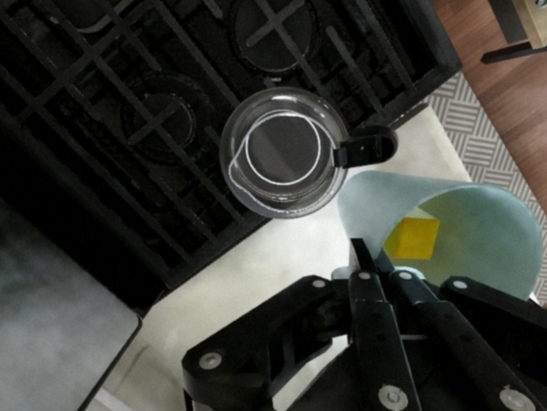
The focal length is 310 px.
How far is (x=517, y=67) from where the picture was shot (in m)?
1.274

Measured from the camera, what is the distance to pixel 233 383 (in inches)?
2.97

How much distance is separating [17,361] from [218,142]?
11.99 inches

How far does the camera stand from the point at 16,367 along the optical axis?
0.295m

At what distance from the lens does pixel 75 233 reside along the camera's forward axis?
0.449 meters

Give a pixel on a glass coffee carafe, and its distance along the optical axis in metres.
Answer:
(300, 132), 0.429 metres

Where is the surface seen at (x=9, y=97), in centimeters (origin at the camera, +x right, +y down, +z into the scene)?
(-35.4, -14.6, 45.6)

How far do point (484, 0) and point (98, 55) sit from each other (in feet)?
4.869

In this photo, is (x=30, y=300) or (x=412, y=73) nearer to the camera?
(x=30, y=300)

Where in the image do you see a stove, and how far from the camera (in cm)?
[125, 232], 47.5 cm

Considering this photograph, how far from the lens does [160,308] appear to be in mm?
549

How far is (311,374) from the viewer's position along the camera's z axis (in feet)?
1.952

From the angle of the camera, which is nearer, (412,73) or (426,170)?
(412,73)

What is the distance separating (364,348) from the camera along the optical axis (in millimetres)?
77

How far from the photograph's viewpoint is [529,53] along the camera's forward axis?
3.396 ft

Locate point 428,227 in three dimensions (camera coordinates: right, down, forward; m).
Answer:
(0.094, 0.014, 0.181)

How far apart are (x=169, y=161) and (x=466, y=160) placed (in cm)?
138.8

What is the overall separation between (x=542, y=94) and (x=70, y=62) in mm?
1734

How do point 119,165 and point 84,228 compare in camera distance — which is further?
point 119,165
